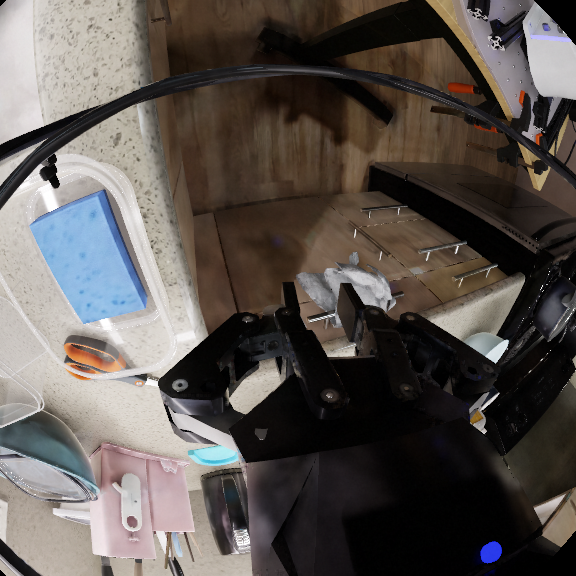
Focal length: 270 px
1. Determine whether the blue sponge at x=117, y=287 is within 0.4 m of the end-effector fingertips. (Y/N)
Y
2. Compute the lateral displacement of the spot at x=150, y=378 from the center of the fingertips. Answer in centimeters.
Should be 18.2 cm left.
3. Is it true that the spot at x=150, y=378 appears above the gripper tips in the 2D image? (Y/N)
N.
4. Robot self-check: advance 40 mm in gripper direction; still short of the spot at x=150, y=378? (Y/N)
Y
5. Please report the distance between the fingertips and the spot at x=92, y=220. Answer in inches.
My estimate: 6.8 in.
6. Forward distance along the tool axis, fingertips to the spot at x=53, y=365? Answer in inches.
1.7 in more.
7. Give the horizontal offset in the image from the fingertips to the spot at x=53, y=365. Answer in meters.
Approximately 0.312 m left.
